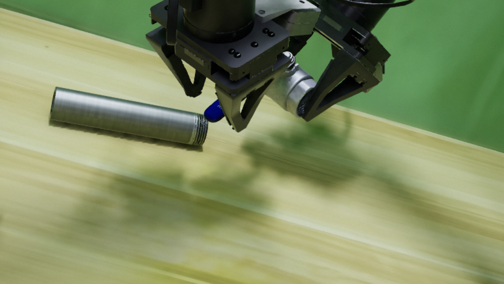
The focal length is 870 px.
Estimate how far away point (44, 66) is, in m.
0.93
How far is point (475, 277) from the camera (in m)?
0.79
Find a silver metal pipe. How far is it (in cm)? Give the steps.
Location: (137, 114)
Edges: (51, 102), (207, 130)
Apparent size = sqrt((207 - 51)^2 + (130 - 102)^2) = 158 px
Actual size: about 15.1 cm
Depth = focal length * actual size / apparent size = 870 * 15.1 / 158 = 83.1 cm
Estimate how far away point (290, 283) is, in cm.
69.3
